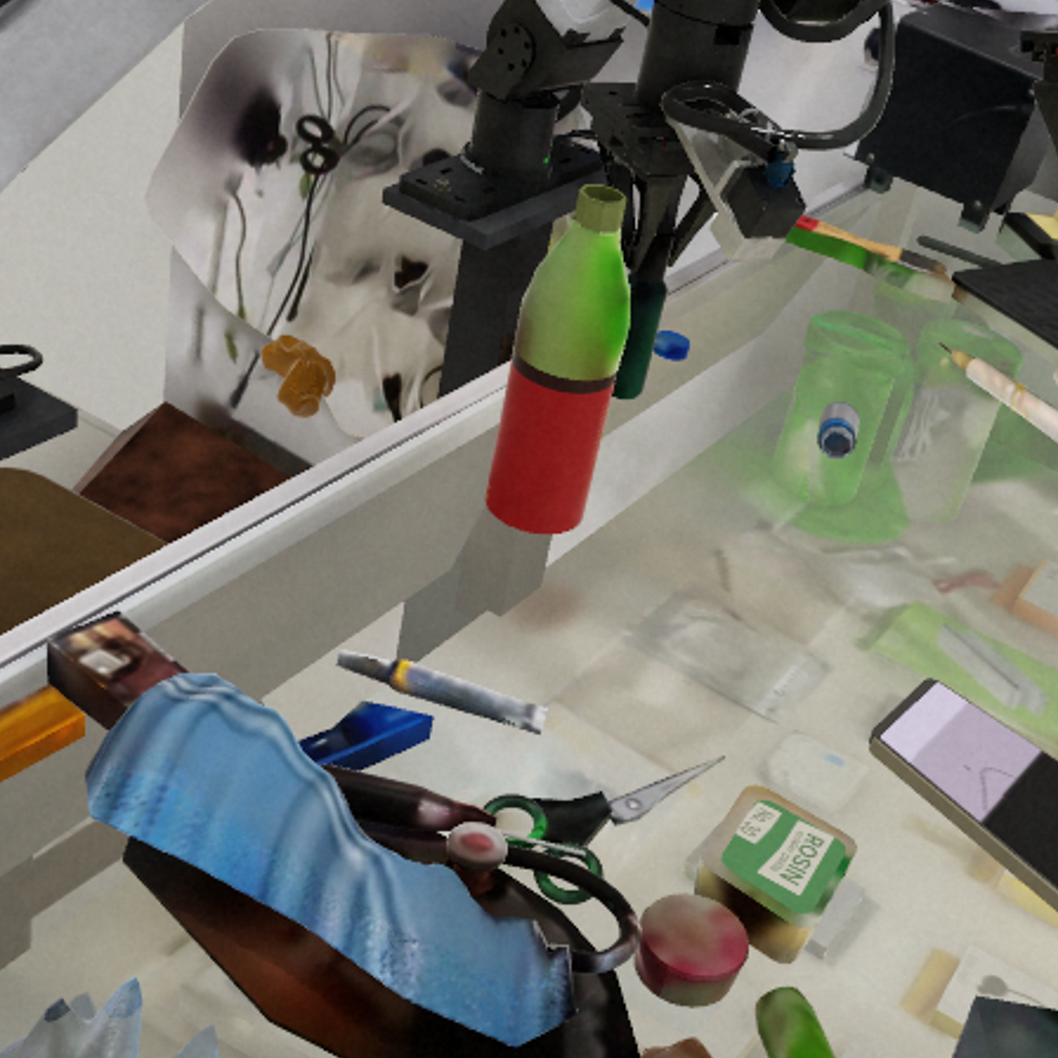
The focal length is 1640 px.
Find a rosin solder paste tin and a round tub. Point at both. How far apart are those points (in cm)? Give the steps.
Rosin solder paste tin: pixel (766, 856), depth ≈ 69.7 cm
Round tub: pixel (686, 929), depth ≈ 66.1 cm
Gap across the image ≈ 4.2 cm
Depth gap = 69.7 − 66.1 = 3.6 cm
Distance = √(gap across the image² + depth gap²) = √(4.2² + 3.6²) = 5.5 cm
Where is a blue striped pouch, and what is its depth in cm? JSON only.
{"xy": [374, 964], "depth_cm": 59.5}
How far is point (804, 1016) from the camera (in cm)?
63.2
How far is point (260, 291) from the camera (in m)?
2.037
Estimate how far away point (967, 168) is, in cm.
140.3
